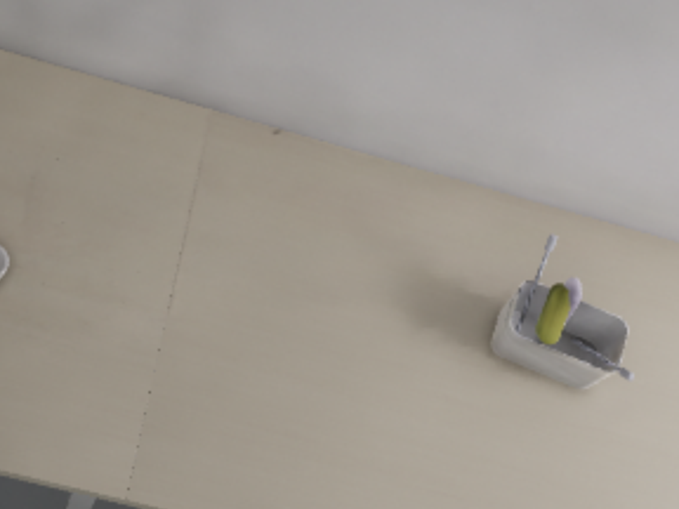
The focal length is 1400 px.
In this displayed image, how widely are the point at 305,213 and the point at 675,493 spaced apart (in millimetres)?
756

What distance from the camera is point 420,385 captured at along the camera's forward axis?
2237 mm

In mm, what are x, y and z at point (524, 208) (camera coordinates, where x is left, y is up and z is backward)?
(-318, 78, -2436)

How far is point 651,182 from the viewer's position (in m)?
2.348

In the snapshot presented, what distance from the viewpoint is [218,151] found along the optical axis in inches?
91.30

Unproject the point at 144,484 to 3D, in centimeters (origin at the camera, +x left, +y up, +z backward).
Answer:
(28.8, -34.0, -204.2)

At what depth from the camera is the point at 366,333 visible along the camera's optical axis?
225.0cm

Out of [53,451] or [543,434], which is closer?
[53,451]

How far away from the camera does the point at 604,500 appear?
2238 mm

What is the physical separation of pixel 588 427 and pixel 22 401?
2.986ft

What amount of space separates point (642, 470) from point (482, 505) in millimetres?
291

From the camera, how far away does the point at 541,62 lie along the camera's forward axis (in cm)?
211.6

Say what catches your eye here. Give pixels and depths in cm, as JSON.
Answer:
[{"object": "container", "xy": [567, 345], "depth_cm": 233.9}]

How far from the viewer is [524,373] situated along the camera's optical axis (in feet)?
7.538

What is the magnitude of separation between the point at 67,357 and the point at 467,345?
0.652 metres

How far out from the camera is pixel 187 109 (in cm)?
233.8
